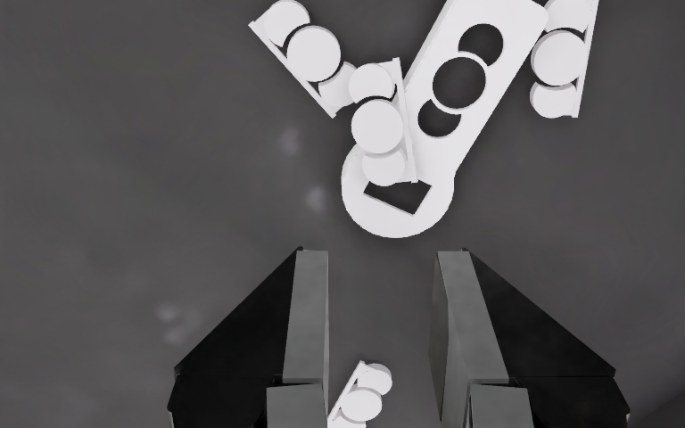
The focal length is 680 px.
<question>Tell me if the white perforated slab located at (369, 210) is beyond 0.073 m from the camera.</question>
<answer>yes</answer>
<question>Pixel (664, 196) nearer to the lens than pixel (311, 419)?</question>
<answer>no</answer>
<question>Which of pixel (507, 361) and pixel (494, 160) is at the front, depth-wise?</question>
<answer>pixel (507, 361)</answer>
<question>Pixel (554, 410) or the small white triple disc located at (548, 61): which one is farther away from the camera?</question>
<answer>small white triple disc located at (548, 61)</answer>
